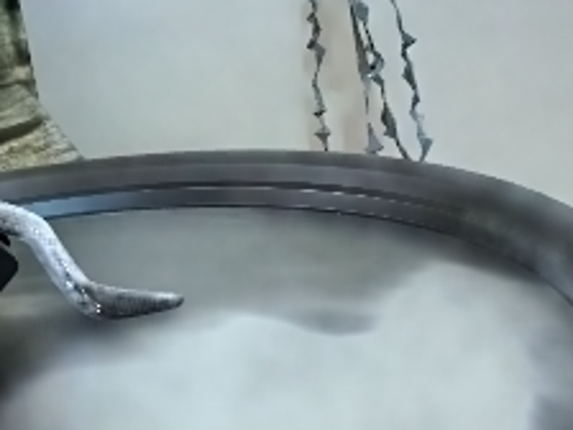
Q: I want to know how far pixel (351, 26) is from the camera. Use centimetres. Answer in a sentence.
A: Pixel (351, 26) sits 83.1 cm from the camera.
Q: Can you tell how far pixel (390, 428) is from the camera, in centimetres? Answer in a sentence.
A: Pixel (390, 428) is at a depth of 40.4 cm.
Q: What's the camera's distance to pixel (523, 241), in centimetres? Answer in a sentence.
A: The photo places pixel (523, 241) at a depth of 50.6 cm.
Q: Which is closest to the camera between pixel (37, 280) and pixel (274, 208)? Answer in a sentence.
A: Checking pixel (37, 280) against pixel (274, 208), the one with less depth is pixel (37, 280).
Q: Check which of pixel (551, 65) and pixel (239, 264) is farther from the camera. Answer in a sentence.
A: Out of pixel (551, 65) and pixel (239, 264), the one further from the camera is pixel (551, 65).
